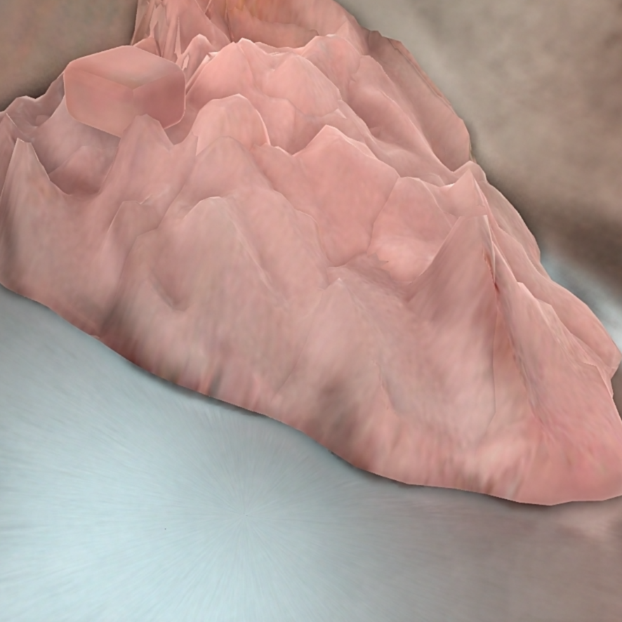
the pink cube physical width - 19 millimetres.
